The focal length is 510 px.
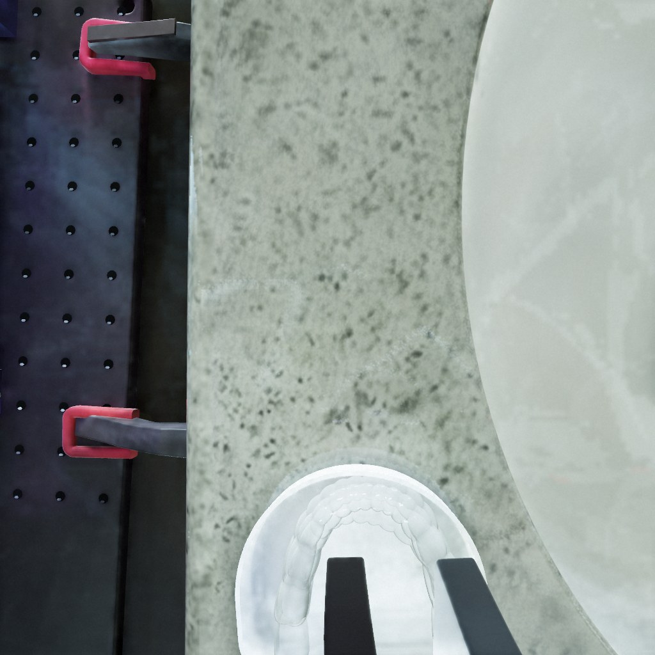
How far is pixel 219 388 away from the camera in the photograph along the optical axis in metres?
0.18

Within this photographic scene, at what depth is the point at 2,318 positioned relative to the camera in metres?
0.29

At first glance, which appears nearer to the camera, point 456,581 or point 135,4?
point 456,581

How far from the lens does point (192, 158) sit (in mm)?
189

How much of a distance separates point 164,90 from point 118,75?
0.03 meters

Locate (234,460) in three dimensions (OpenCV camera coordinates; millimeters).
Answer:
(-33, 47, 184)

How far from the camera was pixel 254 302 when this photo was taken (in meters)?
0.18

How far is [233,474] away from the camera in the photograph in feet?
0.60

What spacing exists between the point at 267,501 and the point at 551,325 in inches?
7.71

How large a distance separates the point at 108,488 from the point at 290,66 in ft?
0.78

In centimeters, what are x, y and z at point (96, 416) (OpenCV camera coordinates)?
(-12.5, 4.8, 27.8)

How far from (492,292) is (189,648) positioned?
8.37 inches

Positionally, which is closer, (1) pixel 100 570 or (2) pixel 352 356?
(2) pixel 352 356

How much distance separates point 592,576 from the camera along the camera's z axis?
9.43 inches

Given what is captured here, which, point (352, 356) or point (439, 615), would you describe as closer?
point (439, 615)

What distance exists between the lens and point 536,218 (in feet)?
0.96

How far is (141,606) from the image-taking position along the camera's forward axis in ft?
0.98

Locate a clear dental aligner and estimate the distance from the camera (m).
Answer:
(299, 587), 0.159 m
